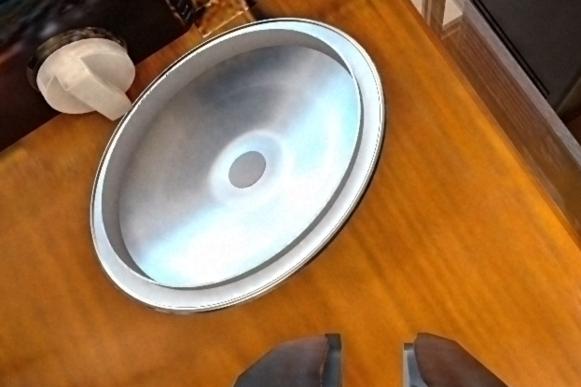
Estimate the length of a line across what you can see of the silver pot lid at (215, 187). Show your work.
Real size ≈ 9.7 cm
Edges: (116, 287), (359, 44)
Apparent size = √((359 - 116)² + (287 - 44)²) = 344 px
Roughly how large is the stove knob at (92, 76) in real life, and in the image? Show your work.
Real size ≈ 2.8 cm
Edges: (39, 69), (132, 83)
Apparent size = √((132 - 39)² + (83 - 69)²) = 94 px
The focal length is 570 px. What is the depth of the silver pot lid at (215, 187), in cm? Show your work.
Distance from the camera = focal length · real size / apparent size = 570 · 9.7 / 344 = 16.1 cm
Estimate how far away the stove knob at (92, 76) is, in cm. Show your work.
Distance from the camera = focal length · real size / apparent size = 570 · 2.8 / 94 = 17.0 cm
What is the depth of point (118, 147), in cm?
18.4
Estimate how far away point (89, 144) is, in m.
0.193
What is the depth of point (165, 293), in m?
0.152
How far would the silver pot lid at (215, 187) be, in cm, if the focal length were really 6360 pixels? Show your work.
Distance from the camera = focal length · real size / apparent size = 6360 · 9.7 / 344 = 179.3 cm
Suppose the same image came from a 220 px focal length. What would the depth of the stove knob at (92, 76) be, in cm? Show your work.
Distance from the camera = focal length · real size / apparent size = 220 · 2.8 / 94 = 6.6 cm
